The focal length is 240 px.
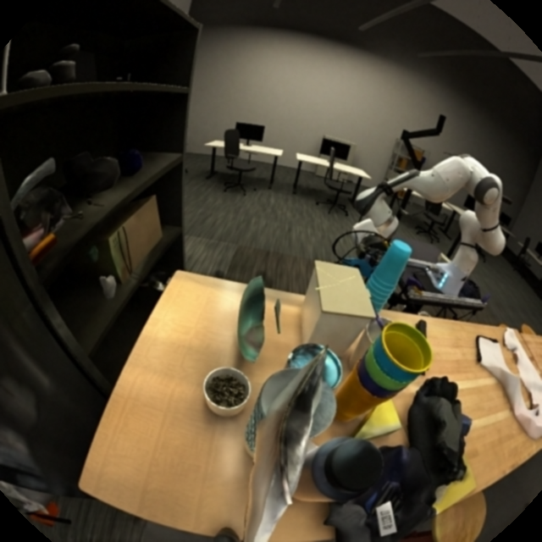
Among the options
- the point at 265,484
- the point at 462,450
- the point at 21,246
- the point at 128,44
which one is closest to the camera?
the point at 265,484

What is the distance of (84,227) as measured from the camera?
544 millimetres

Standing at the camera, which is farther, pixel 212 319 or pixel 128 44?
pixel 128 44

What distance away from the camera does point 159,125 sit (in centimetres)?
96.0

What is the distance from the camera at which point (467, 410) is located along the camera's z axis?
1.351 feet

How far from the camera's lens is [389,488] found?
0.247 m

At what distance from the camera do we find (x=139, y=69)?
765mm

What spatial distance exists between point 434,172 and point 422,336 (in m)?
0.570

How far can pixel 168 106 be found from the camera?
900 millimetres

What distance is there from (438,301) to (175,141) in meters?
1.446

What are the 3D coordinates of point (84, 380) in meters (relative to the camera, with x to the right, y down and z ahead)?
(-0.596, 0.350, 0.546)

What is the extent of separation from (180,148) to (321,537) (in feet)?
4.690

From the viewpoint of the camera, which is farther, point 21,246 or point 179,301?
point 179,301

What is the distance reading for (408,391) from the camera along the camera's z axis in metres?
0.460

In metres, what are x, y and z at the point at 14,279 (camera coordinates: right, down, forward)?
(-0.523, 0.016, 0.288)

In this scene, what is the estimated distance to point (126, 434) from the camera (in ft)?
0.959

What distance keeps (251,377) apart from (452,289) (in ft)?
3.248
